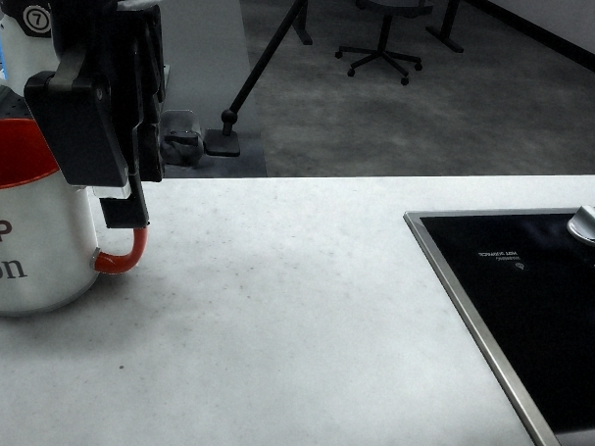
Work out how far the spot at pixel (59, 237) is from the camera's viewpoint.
approximately 28.1 cm
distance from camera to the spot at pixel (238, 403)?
approximately 26.7 cm
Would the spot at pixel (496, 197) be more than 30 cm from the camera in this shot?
yes
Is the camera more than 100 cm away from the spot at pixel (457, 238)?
no
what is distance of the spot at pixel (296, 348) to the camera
approximately 30.1 cm
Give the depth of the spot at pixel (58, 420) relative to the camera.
approximately 24.9 cm
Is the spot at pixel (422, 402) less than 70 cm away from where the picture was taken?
yes
